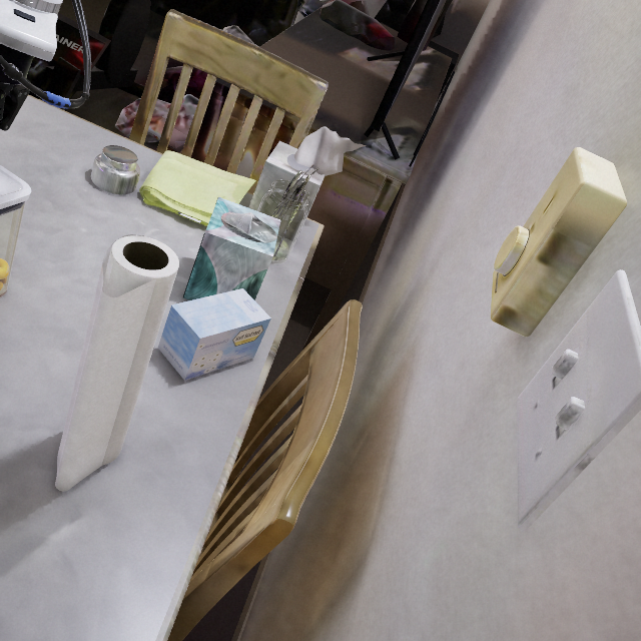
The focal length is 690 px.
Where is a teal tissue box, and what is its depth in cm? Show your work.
Position in the image: (243, 236)
Edges: (199, 246), (266, 271)
Size in the image = sqrt((266 - 199)^2 + (271 - 246)^2) = 72 px
Real size ≈ 10.5 cm
Distance from the camera = focal length * real size / size in the image = 690 * 10.5 / 72 = 100.6 cm
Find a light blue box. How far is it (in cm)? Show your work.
Position in the image: (214, 346)
Edges: (159, 349), (267, 313)
Size in the image = sqrt((267 - 159)^2 + (349 - 313)^2) = 114 px
Real size ≈ 15.8 cm
Distance from the camera = focal length * real size / size in the image = 690 * 15.8 / 114 = 95.6 cm
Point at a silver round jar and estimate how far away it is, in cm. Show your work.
Position in the image: (110, 179)
Edges: (92, 170), (138, 182)
Size in the image = sqrt((138 - 92)^2 + (182 - 170)^2) = 48 px
Real size ≈ 8.0 cm
Distance from the camera = focal length * real size / size in the image = 690 * 8.0 / 48 = 115.0 cm
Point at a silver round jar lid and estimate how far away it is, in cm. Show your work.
Position in the image: (116, 157)
Edges: (102, 153), (137, 161)
Size in the image = sqrt((137 - 102)^2 + (161 - 153)^2) = 36 px
Real size ≈ 5.9 cm
Distance from the camera = focal length * real size / size in the image = 690 * 5.9 / 36 = 113.1 cm
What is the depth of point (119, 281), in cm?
63.7
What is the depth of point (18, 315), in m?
0.921
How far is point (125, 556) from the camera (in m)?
0.723
